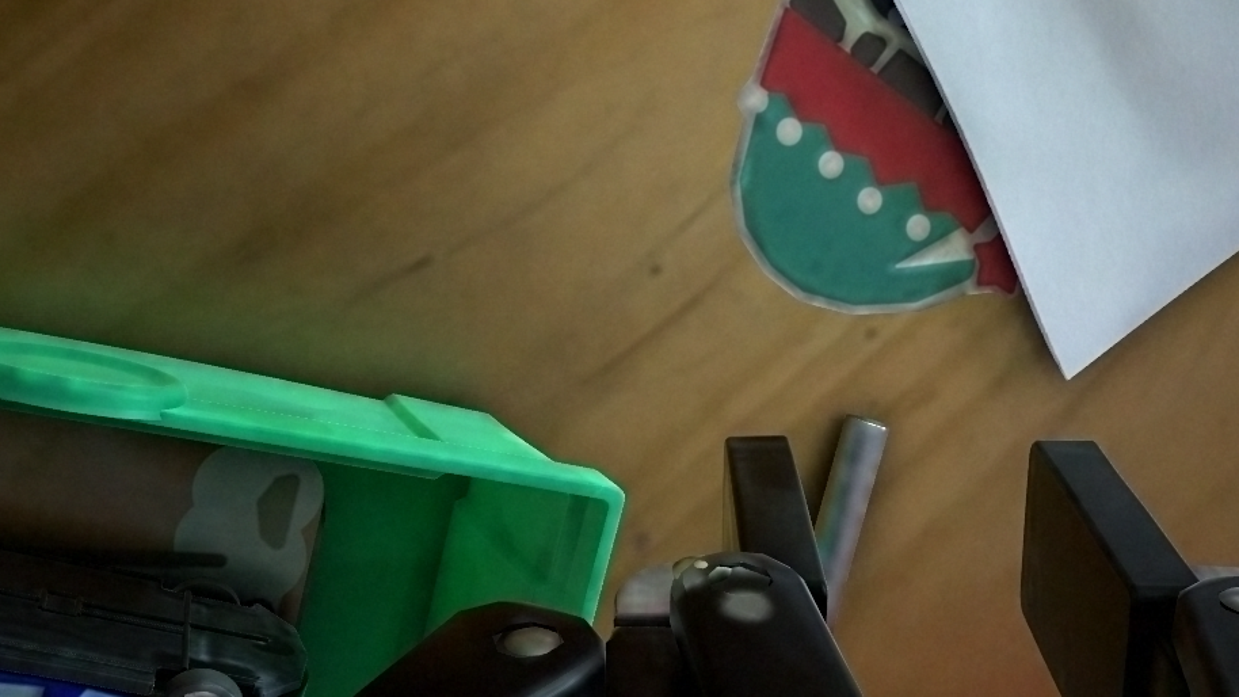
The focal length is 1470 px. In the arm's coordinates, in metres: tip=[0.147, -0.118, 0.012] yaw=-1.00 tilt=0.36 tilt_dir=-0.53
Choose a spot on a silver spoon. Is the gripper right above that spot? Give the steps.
Silver spoon: at (834, 507)
Spot straight below the gripper: (645, 372)
Error right in the picture ≈ 0.034 m
Error up in the picture ≈ -0.025 m
Picture right, in the arm's axes = (cos(yaw), sin(yaw)) = (cos(-1.00), sin(-1.00)) = (0.540, -0.841)
Picture up, in the arm's axes = (-sin(yaw), cos(yaw)) = (0.841, 0.540)
Move = error right * picture right + error up * picture up = 0.034 * (0.540, -0.841) + (-0.025) * (0.841, 0.540) = (-0.003, -0.042) m
Goal = tip + move = (0.147, -0.118) + (-0.003, -0.042) = (0.144, -0.160) m
Distance to move = sqrt((-0.003)^2 + (-0.042)^2) = 0.042 m
Lined up (within 0.02 m)? 0.042 >= 0.02, so no
